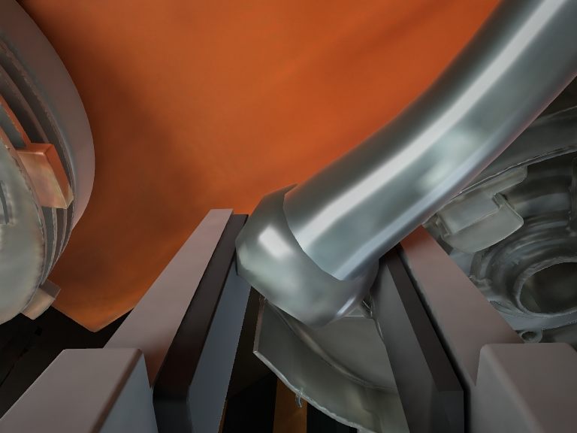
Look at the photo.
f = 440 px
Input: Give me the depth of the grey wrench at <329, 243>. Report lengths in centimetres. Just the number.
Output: 5.0
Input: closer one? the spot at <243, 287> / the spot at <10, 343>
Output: spot at <243, 287>
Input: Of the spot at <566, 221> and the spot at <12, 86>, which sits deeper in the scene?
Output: spot at <566, 221>
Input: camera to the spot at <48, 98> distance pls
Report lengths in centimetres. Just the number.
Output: 9.6
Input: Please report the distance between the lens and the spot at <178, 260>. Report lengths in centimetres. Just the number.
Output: 6.0
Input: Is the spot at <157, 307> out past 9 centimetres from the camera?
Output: No
